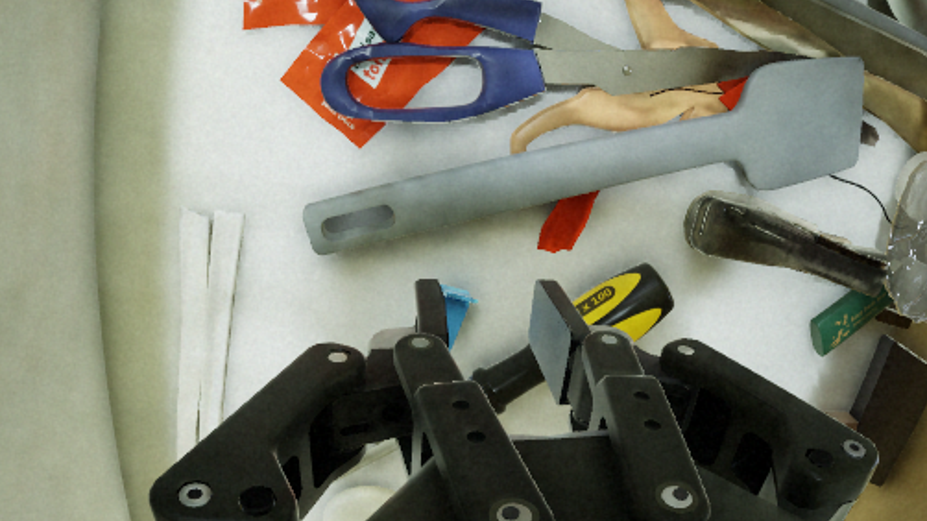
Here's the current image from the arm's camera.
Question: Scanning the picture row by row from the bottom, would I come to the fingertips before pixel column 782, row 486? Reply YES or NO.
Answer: NO.

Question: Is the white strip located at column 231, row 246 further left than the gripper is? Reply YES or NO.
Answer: YES

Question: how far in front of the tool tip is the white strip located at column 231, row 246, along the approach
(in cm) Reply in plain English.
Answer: The fingertips would draw level with the white strip located at column 231, row 246 after a forward move of 5.6 cm.

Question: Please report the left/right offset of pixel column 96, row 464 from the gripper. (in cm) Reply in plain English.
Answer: The off-center distance of pixel column 96, row 464 from the gripper centerline is 17.6 cm to the left.

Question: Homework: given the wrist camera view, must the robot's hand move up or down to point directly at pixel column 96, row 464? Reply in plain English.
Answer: Seen from the hand camera, aiming at pixel column 96, row 464 calls for a shift down.

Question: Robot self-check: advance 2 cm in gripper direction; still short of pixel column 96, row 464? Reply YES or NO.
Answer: YES

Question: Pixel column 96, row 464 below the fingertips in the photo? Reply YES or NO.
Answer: YES.

